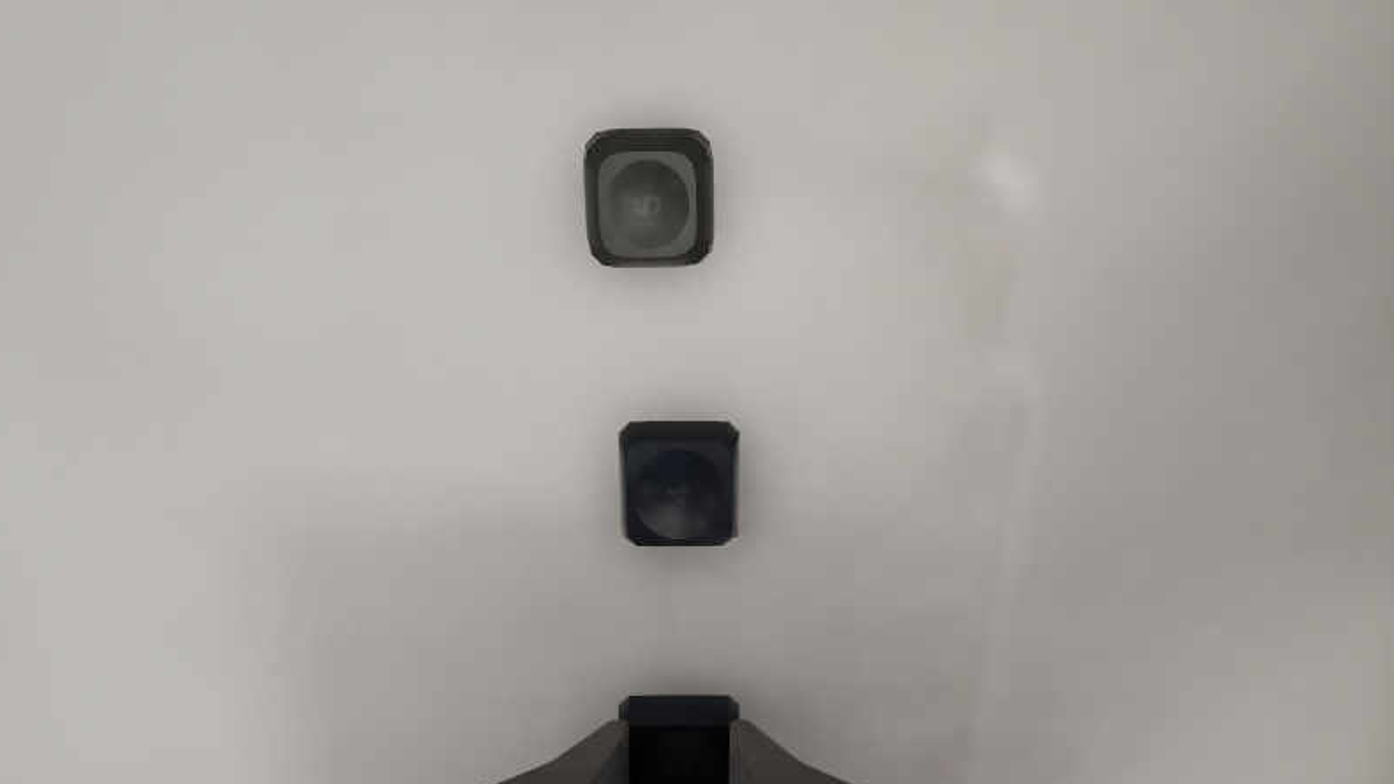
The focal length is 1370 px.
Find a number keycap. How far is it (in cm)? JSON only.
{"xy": [689, 469], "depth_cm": 19.7}
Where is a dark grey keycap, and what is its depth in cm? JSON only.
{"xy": [630, 175], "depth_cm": 18.1}
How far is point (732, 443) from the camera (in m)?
0.20
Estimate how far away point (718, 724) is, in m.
0.19
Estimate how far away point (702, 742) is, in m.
0.19
